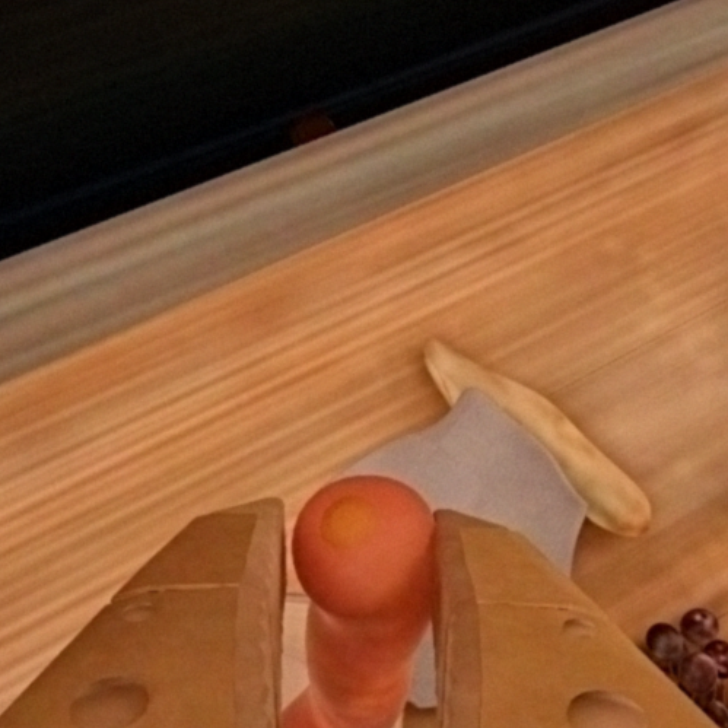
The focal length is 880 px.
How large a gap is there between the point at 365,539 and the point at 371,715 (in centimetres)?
7.7

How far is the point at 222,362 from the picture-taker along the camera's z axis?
0.505 m

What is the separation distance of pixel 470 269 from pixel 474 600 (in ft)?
1.421

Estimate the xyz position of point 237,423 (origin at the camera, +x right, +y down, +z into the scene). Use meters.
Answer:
(-0.072, 0.034, 0.493)

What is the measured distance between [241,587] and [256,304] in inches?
15.74

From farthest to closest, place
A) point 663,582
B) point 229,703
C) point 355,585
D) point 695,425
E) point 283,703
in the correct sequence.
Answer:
1. point 695,425
2. point 663,582
3. point 283,703
4. point 355,585
5. point 229,703

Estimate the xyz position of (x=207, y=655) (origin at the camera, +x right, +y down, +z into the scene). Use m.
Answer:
(-0.019, 0.036, 0.108)

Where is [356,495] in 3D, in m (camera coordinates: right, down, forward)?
(-0.001, 0.025, 0.166)

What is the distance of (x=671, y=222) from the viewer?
0.583m

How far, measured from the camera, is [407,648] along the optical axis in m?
0.182

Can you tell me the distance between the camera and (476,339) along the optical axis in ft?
1.747

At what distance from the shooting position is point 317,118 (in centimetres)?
69.4

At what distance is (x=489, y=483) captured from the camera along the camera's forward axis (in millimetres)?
481

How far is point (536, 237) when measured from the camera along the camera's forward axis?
565mm

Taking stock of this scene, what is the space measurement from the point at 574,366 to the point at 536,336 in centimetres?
3.0

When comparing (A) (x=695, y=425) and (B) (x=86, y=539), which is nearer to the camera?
(B) (x=86, y=539)

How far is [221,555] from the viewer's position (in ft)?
0.467

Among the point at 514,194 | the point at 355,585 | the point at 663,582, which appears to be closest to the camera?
the point at 355,585

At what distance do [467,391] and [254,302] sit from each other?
0.137m

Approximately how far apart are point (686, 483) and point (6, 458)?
38.6 cm

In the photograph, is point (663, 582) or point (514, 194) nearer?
point (663, 582)

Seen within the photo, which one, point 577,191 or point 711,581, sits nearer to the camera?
point 711,581

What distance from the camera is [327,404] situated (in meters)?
0.505
